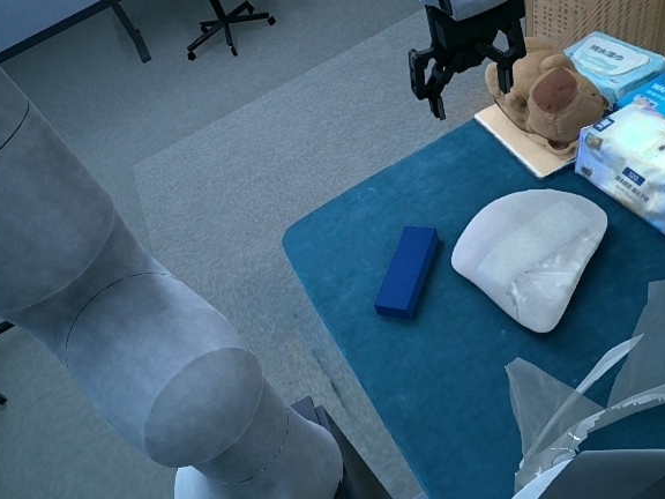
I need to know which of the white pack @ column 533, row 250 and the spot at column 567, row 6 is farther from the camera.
spot at column 567, row 6
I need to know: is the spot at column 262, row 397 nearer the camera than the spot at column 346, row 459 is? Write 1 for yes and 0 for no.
1
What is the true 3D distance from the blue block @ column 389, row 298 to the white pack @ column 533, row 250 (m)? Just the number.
0.208
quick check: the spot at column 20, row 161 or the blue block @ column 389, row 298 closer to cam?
spot at column 20, row 161
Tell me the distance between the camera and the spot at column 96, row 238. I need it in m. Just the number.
0.334
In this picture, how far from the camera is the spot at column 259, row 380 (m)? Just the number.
0.381
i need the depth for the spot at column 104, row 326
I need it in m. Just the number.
0.374
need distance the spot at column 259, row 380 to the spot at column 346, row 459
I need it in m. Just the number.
0.376
